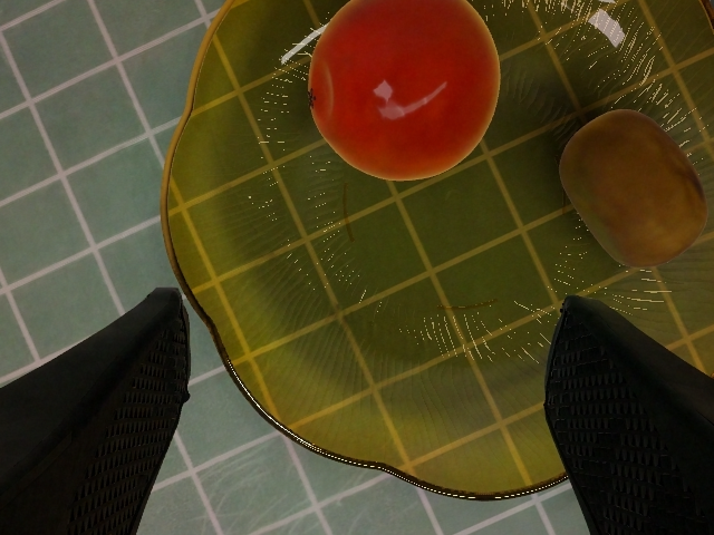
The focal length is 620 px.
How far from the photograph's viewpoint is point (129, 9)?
0.297 metres

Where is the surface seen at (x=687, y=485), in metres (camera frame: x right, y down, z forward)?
(0.039, 0.026, 0.073)

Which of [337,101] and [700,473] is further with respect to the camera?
[337,101]

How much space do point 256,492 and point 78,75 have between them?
21.7 cm

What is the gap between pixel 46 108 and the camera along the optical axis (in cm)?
29.8

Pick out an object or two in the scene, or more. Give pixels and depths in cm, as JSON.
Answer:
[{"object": "red fruit", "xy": [434, 106], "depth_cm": 21.5}, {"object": "brown kiwi fruit", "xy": [650, 177], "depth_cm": 23.2}]

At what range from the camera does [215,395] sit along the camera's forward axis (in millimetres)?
292

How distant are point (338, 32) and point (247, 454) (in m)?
0.191

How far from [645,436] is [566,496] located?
0.737 feet

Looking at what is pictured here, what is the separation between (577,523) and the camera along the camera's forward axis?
0.285 meters

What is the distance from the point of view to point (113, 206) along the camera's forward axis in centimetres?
29.6

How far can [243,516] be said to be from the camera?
0.291 meters

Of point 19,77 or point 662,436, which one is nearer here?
point 662,436

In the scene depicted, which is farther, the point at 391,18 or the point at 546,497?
the point at 546,497

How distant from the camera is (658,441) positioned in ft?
0.267

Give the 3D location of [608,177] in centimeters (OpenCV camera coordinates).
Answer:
(9.7, -3.5, 23.8)

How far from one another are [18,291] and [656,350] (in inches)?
11.47

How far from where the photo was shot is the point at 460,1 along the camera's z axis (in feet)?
0.732
